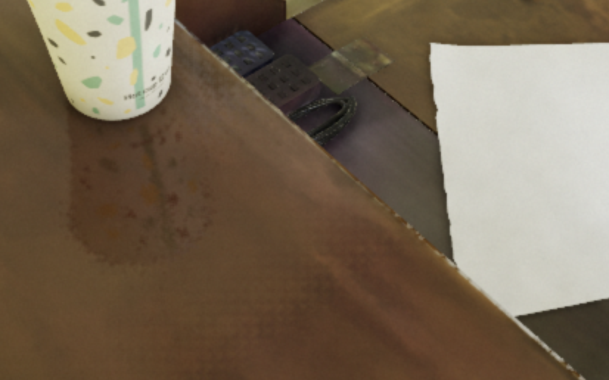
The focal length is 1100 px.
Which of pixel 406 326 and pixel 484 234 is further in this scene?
pixel 484 234

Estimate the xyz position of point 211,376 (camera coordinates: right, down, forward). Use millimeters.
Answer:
(-41, 83, 490)

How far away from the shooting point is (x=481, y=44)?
0.999 metres

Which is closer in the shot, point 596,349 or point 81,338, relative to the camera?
point 81,338

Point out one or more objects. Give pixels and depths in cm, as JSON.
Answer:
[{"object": "paper cup", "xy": [117, 3], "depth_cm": 51.2}, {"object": "black cable", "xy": [328, 134], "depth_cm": 90.9}]

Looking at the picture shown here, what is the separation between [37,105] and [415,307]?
9.21 inches

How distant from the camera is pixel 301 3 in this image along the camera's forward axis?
1.525 metres

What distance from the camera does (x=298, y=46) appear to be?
0.991 m

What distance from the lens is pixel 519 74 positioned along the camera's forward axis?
972 mm

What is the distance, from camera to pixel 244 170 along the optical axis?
0.566m

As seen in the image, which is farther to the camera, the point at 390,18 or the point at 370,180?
the point at 390,18

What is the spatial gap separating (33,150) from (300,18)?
18.97 inches

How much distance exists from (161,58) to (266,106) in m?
0.064

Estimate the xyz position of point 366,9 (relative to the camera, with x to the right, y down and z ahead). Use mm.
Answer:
(58, -168, 1026)

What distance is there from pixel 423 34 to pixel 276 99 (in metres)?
0.171

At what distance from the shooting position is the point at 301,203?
55.2cm

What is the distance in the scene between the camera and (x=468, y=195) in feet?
2.882

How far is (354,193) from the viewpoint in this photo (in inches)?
21.90
